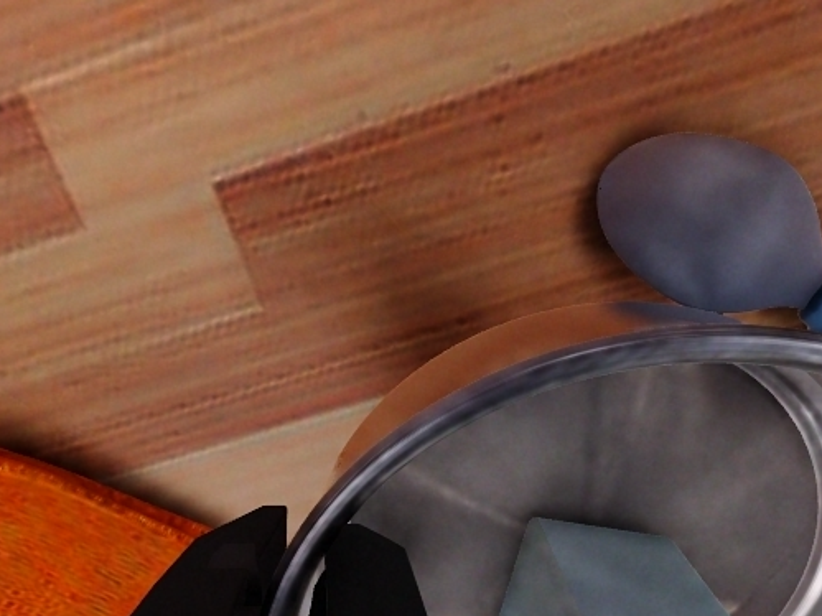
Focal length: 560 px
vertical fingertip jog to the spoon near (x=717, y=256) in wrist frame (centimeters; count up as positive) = +4
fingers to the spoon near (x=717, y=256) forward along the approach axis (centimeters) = 4
